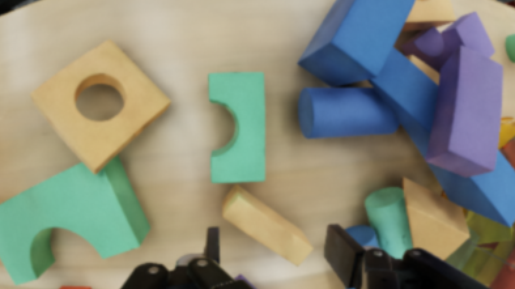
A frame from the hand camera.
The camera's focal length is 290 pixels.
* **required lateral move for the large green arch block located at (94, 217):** Left.
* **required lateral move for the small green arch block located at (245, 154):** Left.
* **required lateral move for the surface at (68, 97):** Left.
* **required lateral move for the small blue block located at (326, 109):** Right.
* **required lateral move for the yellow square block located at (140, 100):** Left.
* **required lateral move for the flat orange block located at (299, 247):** Right.
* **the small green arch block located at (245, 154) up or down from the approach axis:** Up.
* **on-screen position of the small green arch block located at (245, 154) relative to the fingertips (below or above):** Above.
